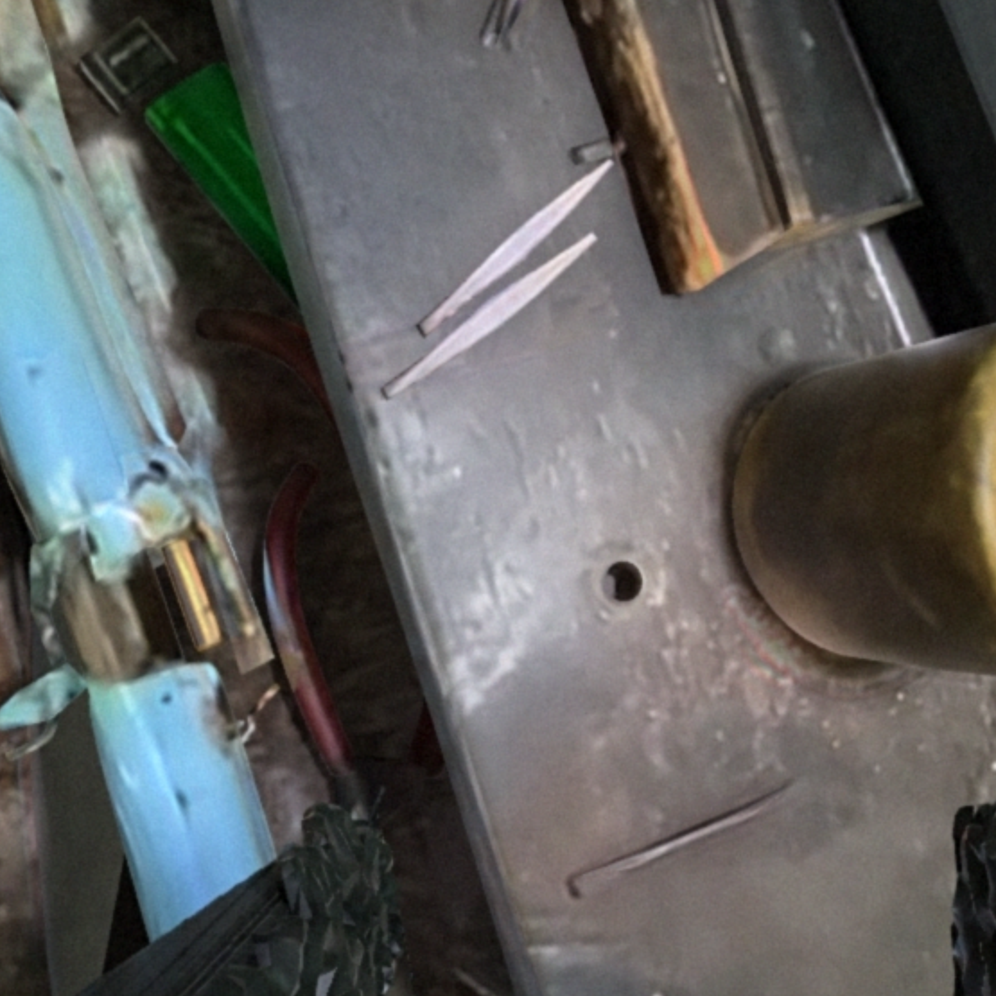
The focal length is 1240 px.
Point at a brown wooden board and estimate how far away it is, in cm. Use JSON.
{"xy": [663, 108], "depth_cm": 22.5}
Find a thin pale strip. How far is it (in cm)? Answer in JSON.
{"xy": [526, 286], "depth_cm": 22.9}
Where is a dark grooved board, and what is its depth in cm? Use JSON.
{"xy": [783, 8], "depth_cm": 23.1}
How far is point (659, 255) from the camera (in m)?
0.237
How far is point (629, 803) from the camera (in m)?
0.229
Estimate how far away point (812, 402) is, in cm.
22.3
